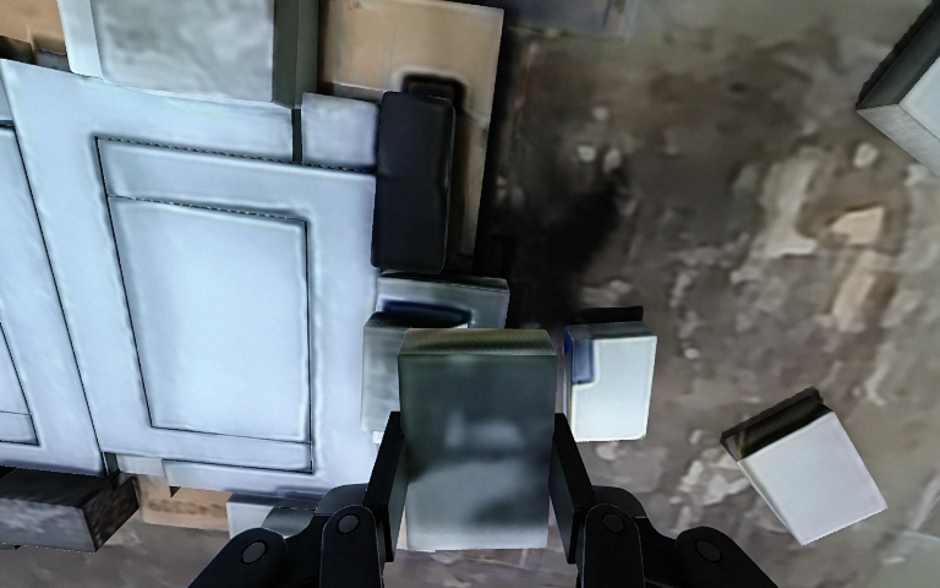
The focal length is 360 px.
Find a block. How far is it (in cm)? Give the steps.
Position in the image: (473, 388)
Edges: (405, 439), (552, 439)
Span in the image = 552 - 405 = 147 px
Actual span ≈ 4.7 cm
Distance from the camera = focal length × actual span / span in the image = 360 × 4.7 / 147 = 11.5 cm
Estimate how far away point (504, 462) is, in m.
0.12
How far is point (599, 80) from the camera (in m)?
0.16
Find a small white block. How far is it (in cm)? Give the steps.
Position in the image: (602, 360)
Edges: (610, 322), (610, 439)
Span in the image = 439 - 322 = 117 px
Actual span ≈ 6.3 cm
Distance from the camera = focal length × actual span / span in the image = 360 × 6.3 / 117 = 19.4 cm
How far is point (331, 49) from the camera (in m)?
0.14
